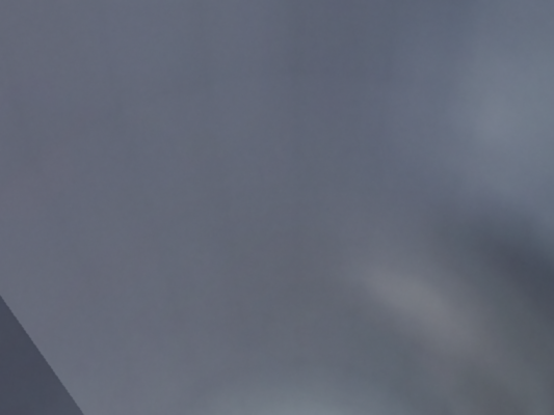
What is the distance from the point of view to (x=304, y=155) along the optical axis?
0.076 meters

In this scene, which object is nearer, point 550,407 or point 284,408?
point 550,407

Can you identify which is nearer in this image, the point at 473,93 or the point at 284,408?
the point at 473,93

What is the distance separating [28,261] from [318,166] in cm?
3.5

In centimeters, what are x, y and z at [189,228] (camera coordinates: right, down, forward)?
(-1.1, 0.3, 8.2)

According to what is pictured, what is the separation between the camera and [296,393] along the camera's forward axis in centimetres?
12.8

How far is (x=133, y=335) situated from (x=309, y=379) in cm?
4.6

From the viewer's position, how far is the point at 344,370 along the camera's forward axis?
12.0 centimetres

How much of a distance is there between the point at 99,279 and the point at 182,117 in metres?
0.023

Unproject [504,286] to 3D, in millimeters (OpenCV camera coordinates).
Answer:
(28, 10, 76)

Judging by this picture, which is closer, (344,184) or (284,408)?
(344,184)

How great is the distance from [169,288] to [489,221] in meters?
0.044

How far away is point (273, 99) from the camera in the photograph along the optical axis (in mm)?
69

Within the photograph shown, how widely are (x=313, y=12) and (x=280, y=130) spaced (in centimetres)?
1.7

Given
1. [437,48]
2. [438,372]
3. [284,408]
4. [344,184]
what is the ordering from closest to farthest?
[437,48] → [344,184] → [438,372] → [284,408]

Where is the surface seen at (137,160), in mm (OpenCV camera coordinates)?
(-15, -5, 69)

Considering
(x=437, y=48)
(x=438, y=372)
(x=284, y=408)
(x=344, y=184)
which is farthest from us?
(x=284, y=408)

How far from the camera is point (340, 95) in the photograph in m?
0.068

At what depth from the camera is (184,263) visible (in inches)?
3.40

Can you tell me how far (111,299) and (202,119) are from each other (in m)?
0.027

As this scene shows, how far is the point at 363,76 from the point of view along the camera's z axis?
66 mm

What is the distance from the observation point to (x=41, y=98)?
0.177ft

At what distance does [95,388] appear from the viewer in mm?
85
